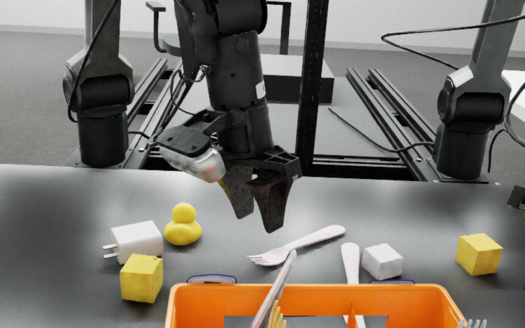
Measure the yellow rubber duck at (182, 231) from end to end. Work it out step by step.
True size ≈ 5.1 cm
Edges: (176, 245), (193, 207)
Size in the image = √((193 − 176)² + (245 − 207)²) = 42 px
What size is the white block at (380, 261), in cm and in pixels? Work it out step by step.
True size ≈ 4.7 cm
Edges: (363, 266), (401, 256)
Size in the image = √((401 − 363)² + (266 − 256)²) = 39 px
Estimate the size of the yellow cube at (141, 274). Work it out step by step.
True size ≈ 4.8 cm
Edges: (138, 301), (144, 254)
Size in the image = √((144 − 138)² + (301 − 254)²) = 47 px
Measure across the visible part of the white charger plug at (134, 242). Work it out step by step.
True size ≈ 6.6 cm
Edges: (103, 248), (161, 237)
Size in the image = √((161 − 103)² + (248 − 237)²) = 59 px
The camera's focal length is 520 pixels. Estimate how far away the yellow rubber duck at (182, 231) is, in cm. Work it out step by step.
Depth = focal length × true size / size in the image = 520 × 5.1 / 42 = 63.1 cm
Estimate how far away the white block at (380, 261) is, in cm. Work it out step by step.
Depth = focal length × true size / size in the image = 520 × 4.7 / 39 = 62.7 cm
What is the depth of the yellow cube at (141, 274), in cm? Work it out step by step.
Depth = focal length × true size / size in the image = 520 × 4.8 / 47 = 53.1 cm
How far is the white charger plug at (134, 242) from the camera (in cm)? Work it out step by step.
Depth = focal length × true size / size in the image = 520 × 6.6 / 59 = 58.2 cm
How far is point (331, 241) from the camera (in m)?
0.67
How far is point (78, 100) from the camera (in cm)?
78.0
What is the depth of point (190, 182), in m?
0.81
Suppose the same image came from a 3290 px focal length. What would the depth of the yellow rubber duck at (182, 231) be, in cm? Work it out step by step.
Depth = focal length × true size / size in the image = 3290 × 5.1 / 42 = 399.5 cm
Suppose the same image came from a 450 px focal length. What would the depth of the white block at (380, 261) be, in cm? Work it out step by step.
Depth = focal length × true size / size in the image = 450 × 4.7 / 39 = 54.2 cm
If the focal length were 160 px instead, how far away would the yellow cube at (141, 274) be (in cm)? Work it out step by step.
Depth = focal length × true size / size in the image = 160 × 4.8 / 47 = 16.3 cm
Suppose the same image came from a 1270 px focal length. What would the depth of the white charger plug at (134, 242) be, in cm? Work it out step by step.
Depth = focal length × true size / size in the image = 1270 × 6.6 / 59 = 142.1 cm
